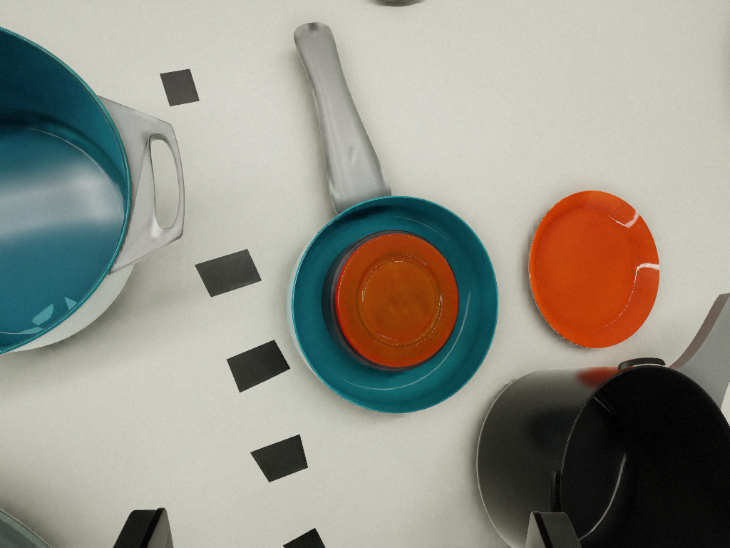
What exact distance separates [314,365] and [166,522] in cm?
16.6

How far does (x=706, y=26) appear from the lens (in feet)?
1.288

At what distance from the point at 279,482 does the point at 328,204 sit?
0.486 feet

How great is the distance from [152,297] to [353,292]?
9.8 cm

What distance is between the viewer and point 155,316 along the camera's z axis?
0.861ft

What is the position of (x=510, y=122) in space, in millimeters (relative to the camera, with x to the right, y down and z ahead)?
(90, -94, 334)

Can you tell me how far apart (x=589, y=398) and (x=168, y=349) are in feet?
0.654

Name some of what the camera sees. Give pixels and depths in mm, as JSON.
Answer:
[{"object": "small red plate", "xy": [606, 280], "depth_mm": 349}, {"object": "orange topped disc", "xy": [410, 312], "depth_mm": 277}]

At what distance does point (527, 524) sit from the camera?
254 mm

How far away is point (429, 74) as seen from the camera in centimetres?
31.8

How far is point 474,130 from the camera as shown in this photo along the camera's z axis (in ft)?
1.068

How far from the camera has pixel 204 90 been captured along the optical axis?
0.276m

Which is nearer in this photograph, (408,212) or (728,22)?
(408,212)

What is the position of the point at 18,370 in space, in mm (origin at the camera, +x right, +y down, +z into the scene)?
(-156, 44, 243)

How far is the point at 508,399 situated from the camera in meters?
0.296

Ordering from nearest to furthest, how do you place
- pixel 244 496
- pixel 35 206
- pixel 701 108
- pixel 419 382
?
pixel 35 206
pixel 244 496
pixel 419 382
pixel 701 108

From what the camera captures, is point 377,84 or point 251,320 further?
point 377,84

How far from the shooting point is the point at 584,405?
24.1 centimetres
